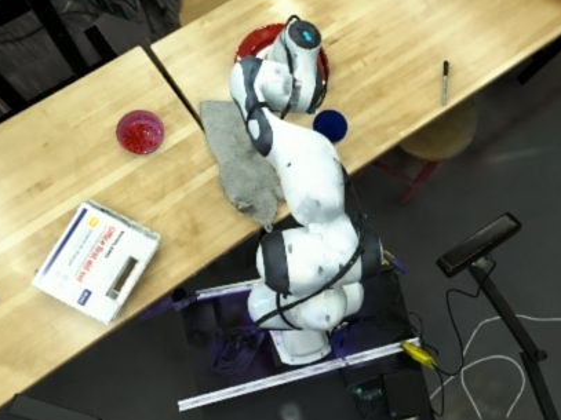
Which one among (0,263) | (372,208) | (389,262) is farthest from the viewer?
(372,208)

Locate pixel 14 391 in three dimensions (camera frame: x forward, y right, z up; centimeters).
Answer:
(153.4, -61.9, -43.0)

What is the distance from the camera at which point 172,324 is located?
249.3 cm

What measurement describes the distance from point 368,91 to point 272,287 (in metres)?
0.872

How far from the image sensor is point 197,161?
1.666 metres

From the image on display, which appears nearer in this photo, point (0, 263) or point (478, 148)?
point (0, 263)

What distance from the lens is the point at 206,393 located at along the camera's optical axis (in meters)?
1.688

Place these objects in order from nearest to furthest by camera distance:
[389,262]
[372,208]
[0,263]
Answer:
[0,263], [389,262], [372,208]

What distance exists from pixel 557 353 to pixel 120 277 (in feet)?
6.233

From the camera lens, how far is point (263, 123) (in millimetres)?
1116

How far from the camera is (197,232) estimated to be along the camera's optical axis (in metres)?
1.630

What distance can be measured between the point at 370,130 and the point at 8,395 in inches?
44.11

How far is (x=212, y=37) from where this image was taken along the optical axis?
5.701 ft

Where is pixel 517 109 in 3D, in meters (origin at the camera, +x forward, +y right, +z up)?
(2.755, 1.101, 0.465)

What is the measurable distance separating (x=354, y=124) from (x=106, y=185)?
677 millimetres

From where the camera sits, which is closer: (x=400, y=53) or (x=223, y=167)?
(x=223, y=167)

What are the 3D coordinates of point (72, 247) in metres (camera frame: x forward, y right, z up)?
(1.529, -0.486, -0.088)

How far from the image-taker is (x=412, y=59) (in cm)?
175.9

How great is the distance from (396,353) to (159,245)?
0.717 m

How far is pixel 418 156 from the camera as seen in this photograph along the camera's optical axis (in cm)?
203.5

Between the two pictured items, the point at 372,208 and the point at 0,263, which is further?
the point at 372,208

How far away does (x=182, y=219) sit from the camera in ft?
5.361

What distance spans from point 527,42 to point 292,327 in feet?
3.792
